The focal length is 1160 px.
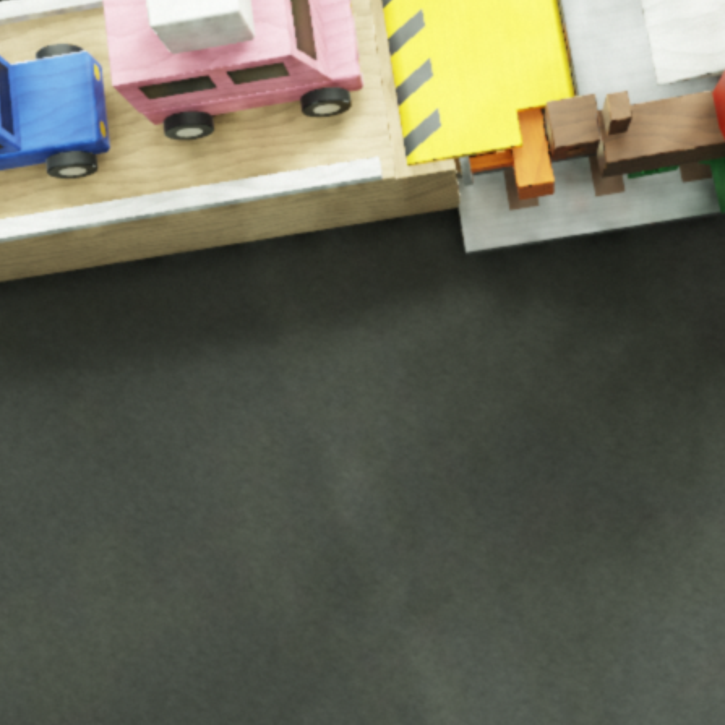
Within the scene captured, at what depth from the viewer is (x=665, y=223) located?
15.25 inches

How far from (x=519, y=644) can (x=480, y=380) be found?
0.283 ft

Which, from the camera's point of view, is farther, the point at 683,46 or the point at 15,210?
the point at 15,210

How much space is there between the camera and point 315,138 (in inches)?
13.78

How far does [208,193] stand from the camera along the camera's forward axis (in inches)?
13.69

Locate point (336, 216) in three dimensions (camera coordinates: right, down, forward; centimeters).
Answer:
(-0.9, -4.9, 38.6)

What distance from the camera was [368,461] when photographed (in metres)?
0.39

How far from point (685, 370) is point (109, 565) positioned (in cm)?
20.4

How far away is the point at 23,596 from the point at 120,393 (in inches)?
2.97

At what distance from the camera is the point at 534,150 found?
34.6cm

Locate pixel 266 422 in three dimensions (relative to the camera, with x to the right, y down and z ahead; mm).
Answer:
(-33, 20, 399)

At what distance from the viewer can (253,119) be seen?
1.157 ft

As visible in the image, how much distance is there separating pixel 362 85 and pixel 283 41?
0.04 meters

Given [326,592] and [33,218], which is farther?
[326,592]

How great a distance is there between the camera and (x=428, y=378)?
394 millimetres

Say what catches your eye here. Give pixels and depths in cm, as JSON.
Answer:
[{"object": "pink van", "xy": [210, 18], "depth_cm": 29.3}, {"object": "underframe", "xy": [609, 20], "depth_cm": 34.3}]

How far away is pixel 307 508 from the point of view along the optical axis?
1.295 feet

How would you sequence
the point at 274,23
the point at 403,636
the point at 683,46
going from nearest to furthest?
the point at 274,23, the point at 683,46, the point at 403,636
